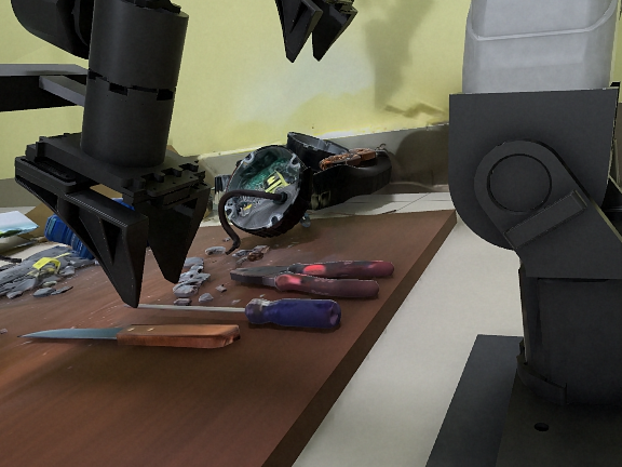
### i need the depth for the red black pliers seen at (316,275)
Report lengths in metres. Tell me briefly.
The depth is 0.500 m.

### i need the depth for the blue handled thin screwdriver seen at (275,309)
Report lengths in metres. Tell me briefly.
The depth is 0.403 m.

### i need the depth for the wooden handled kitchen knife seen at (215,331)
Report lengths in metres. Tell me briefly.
The depth is 0.398 m.

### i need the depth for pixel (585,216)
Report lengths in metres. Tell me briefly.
The depth is 0.189 m.

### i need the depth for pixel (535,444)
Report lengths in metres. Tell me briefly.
The depth is 0.203 m.

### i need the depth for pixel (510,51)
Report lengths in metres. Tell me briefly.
The depth is 0.195 m.

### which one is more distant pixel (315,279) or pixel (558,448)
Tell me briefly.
Pixel (315,279) is further.

